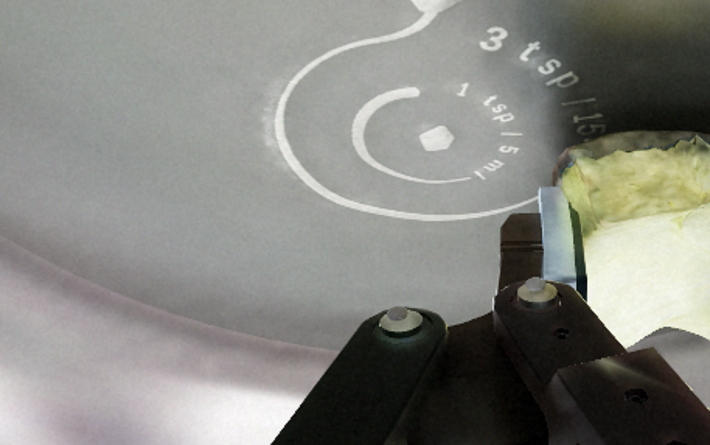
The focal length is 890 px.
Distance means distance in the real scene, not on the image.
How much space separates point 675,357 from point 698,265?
0.283ft

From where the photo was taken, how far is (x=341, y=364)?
0.367 feet

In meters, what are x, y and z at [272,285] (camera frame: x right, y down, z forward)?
(-0.019, 0.015, 0.221)

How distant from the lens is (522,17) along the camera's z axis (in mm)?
138

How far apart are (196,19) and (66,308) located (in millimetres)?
114

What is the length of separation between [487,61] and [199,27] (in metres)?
0.04

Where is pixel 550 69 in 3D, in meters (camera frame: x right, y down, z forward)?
(0.033, -0.026, 0.147)

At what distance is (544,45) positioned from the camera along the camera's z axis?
143 millimetres

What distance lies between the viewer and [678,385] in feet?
0.29

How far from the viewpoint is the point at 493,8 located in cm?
13.7

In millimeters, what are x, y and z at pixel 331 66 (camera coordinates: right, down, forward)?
(-3, -26, 152)

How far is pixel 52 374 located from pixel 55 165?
0.261ft

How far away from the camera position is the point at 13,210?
0.20m

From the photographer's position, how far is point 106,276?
223 mm

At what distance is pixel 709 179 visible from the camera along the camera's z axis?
5.33 inches

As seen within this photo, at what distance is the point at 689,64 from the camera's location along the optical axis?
0.14m

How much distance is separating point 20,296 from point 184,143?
80mm
